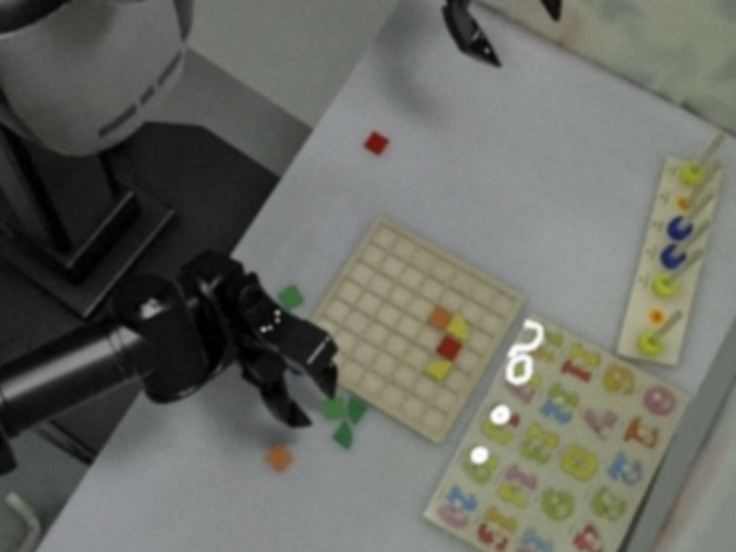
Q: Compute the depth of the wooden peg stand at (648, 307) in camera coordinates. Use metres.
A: 1.67 m.
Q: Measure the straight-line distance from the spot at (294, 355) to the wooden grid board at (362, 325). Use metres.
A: 0.33 m.
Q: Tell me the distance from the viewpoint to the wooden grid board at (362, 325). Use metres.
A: 1.65 m.
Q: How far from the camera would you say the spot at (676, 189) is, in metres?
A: 1.73 m.
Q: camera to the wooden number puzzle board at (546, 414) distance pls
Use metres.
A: 1.60 m.
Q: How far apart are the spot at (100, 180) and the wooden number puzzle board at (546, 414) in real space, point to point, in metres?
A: 0.82 m.
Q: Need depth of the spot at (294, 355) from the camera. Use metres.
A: 1.33 m.
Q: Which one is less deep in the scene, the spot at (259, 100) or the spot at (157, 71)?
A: The spot at (157, 71).
